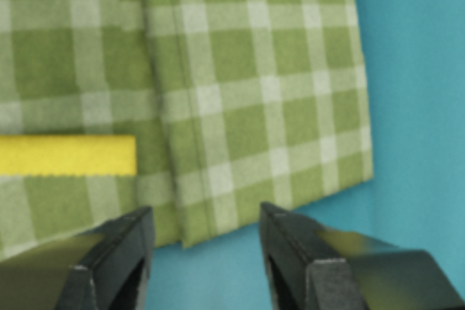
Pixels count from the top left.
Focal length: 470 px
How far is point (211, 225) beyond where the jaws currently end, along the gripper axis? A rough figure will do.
Around 5cm to go.
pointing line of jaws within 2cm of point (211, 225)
no
